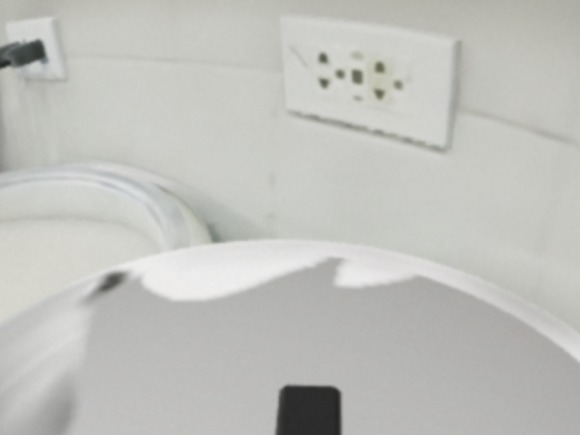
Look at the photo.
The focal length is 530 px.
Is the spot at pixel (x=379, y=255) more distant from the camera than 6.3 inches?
Yes
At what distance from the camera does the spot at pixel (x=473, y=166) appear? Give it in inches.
Somewhere near 12.3 inches.
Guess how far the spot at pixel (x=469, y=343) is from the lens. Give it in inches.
About 8.6 inches from the camera.
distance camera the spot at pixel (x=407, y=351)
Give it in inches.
It's roughly 8.4 inches from the lens.
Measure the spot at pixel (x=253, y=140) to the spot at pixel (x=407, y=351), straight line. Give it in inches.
I get 9.6 inches.
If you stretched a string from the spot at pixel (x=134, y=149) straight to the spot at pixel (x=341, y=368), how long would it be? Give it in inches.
About 14.7 inches, straight-line.
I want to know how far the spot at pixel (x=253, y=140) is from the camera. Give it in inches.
16.2 inches or so.
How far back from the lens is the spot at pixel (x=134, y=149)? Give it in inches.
Roughly 20.0 inches.
